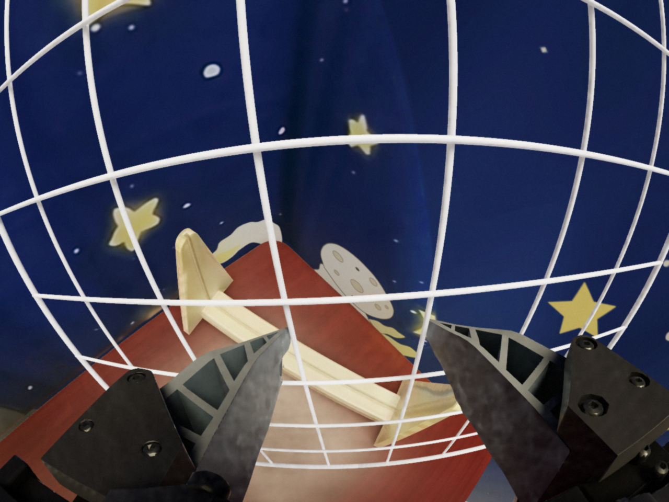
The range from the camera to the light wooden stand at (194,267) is 13.4 inches.
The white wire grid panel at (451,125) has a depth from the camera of 2.5 inches.
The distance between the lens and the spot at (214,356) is 2.8 inches.
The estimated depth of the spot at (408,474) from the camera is 14.1 inches.
